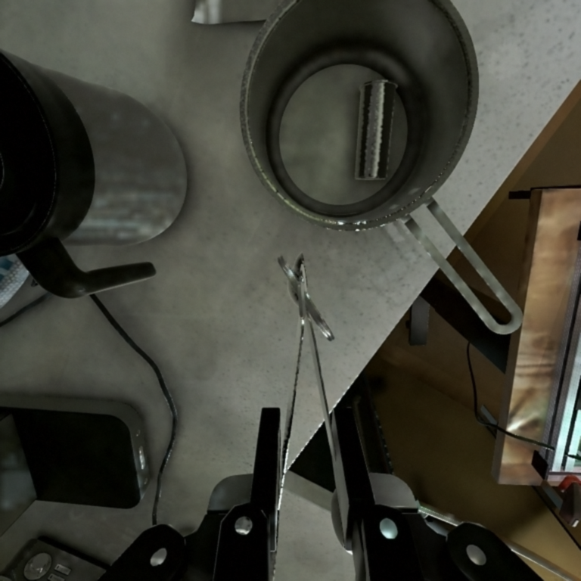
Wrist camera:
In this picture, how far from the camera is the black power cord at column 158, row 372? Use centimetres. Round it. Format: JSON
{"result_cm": 40}
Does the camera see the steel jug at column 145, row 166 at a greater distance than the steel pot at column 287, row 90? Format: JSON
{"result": false}
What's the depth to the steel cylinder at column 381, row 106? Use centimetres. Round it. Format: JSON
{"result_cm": 27}
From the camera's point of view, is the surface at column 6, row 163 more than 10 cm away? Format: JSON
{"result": true}
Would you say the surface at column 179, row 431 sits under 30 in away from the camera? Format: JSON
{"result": true}
